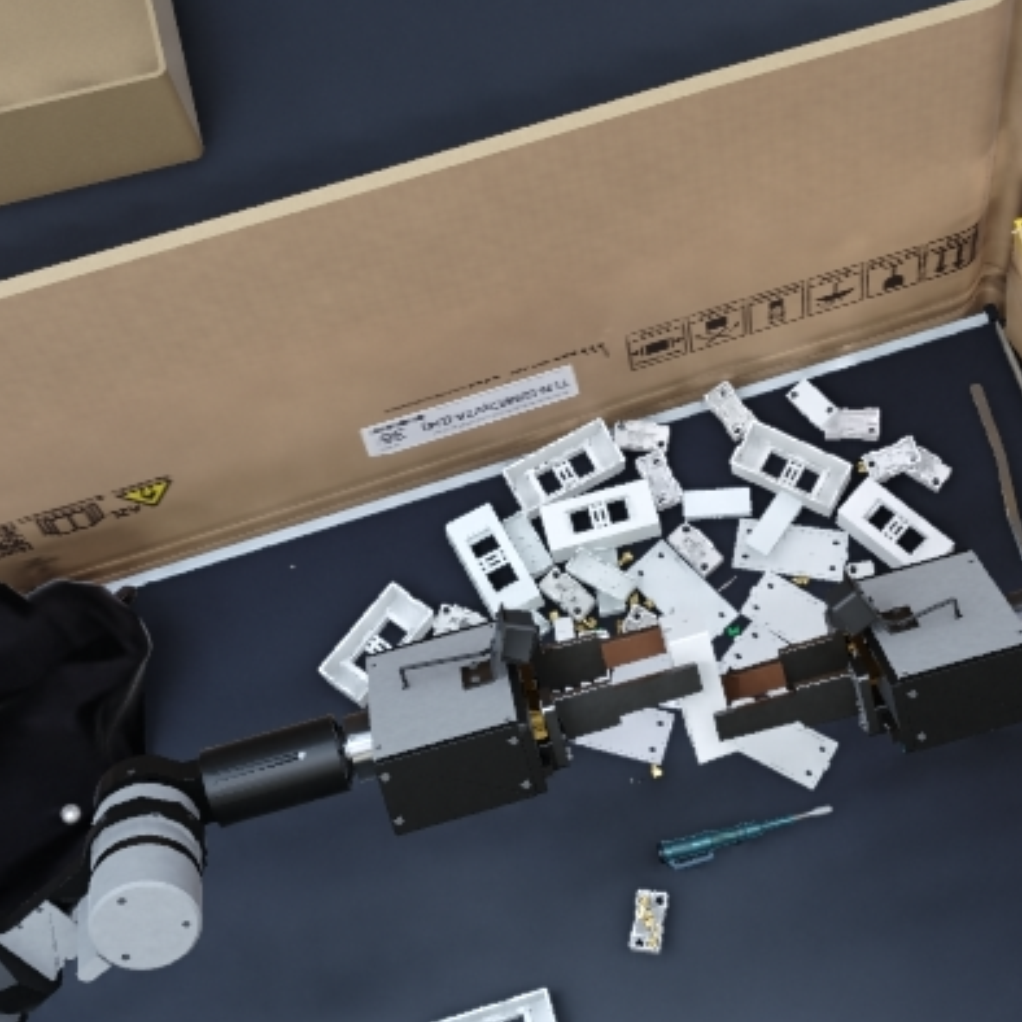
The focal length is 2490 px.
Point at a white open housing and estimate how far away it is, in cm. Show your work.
Location: (556, 455)
Endpoints: (516, 495), (614, 442)
Span in pixels = √((614 − 516)² + (495 − 442)²) = 111 px
Physical span ≈ 7.8 cm
Depth = focal length × physical span / span in pixels = 2490 × 7.8 / 111 = 175.0 cm
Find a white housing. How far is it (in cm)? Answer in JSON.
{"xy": [696, 644], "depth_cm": 136.2}
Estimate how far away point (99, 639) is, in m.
1.59
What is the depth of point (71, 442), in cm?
152.9
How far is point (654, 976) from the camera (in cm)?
162.9
